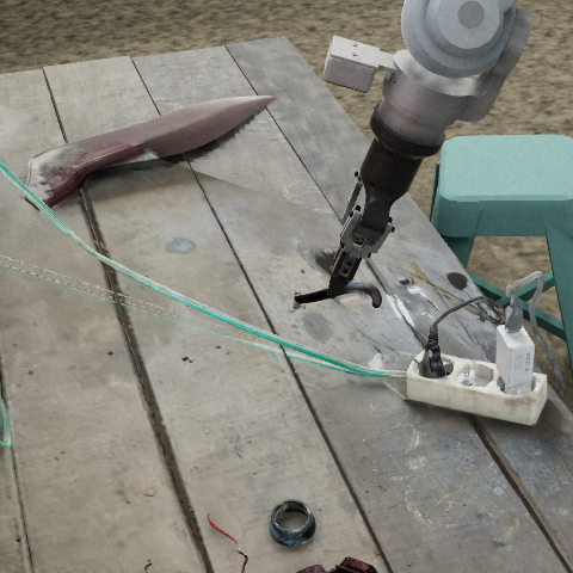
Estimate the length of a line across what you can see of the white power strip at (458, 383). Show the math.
Physical size ≈ 13.6 cm
Edge pixels: (407, 373), (545, 400)
Apparent size = √((545 − 407)² + (400 − 373)²) = 141 px
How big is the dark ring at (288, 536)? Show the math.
Physical size ≈ 4.2 cm
Edge pixels: (268, 522), (316, 522)
Apparent size = 316 − 268 = 48 px
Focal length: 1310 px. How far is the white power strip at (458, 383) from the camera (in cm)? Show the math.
Depth = focal length × physical size ÷ apparent size = 1310 × 13.6 ÷ 141 = 126.4 cm
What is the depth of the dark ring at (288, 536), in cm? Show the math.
Depth = focal length × physical size ÷ apparent size = 1310 × 4.2 ÷ 48 = 114.6 cm
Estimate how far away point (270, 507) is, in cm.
117.5
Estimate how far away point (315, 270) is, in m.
1.510
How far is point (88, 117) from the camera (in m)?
1.900
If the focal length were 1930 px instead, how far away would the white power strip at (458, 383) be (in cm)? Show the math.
Depth = focal length × physical size ÷ apparent size = 1930 × 13.6 ÷ 141 = 186.2 cm
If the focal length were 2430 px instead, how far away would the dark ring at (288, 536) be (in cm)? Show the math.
Depth = focal length × physical size ÷ apparent size = 2430 × 4.2 ÷ 48 = 212.6 cm
